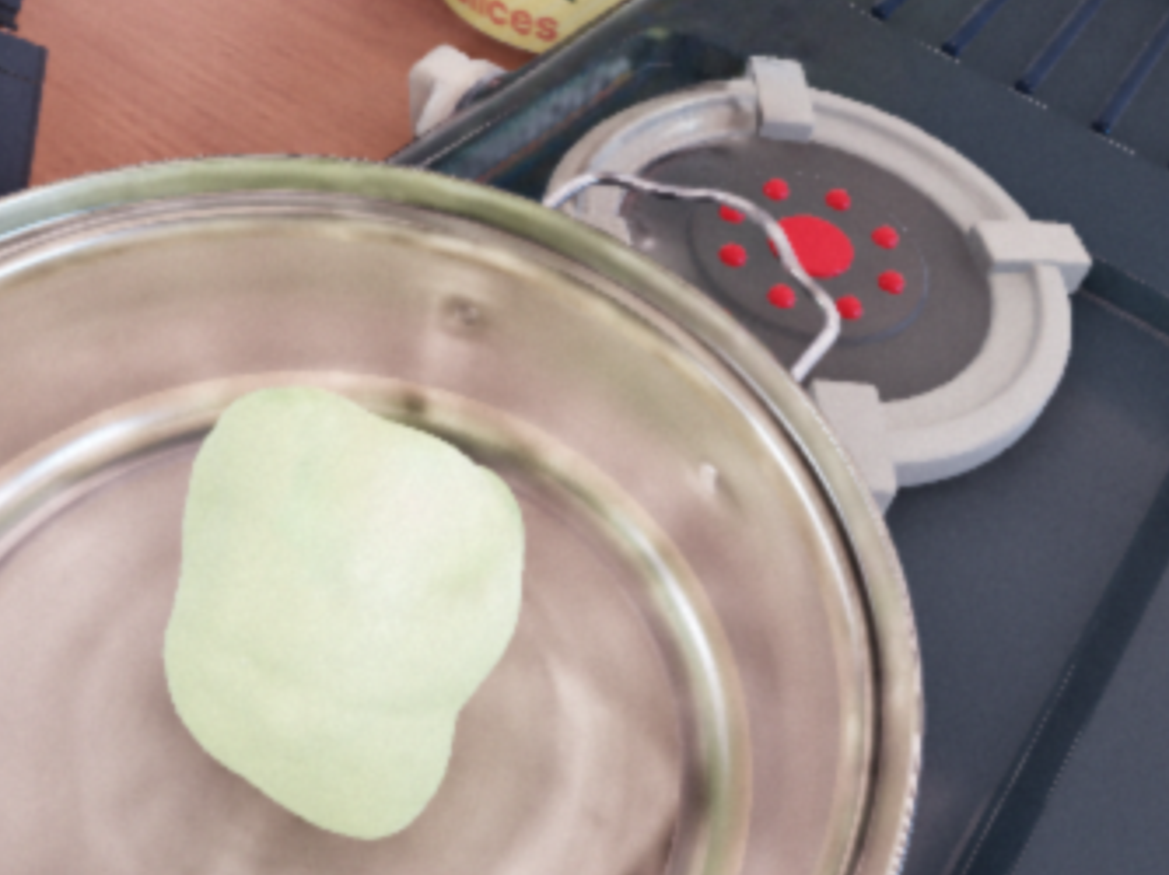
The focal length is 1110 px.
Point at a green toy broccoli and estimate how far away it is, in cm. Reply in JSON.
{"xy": [379, 589], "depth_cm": 8.5}
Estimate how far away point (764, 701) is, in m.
0.109
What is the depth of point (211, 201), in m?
0.112
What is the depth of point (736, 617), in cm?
11.5
